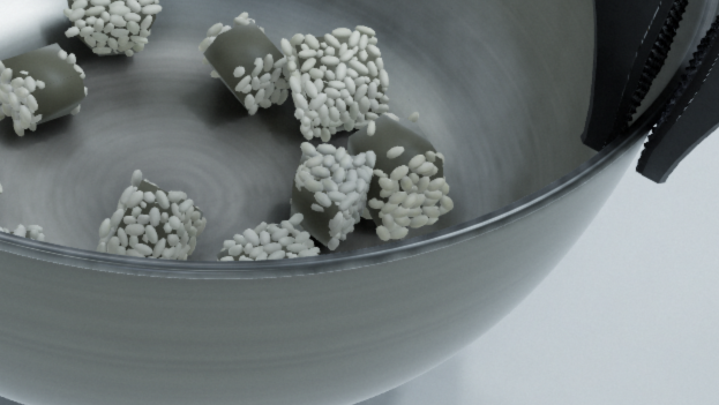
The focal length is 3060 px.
Query: Are the camera and the grain-covered cube at pixel column 350, row 74 more than 100 centimeters apart? Write 1 for yes and 0 for no.
Result: 0
Query: Estimate the distance between the camera and the point at column 384, row 6. Report lengths in cm.
Result: 71.2
Query: Between the point at column 285, row 271 and the point at column 358, row 21, which is nearer the lens?
Result: point at column 285, row 271
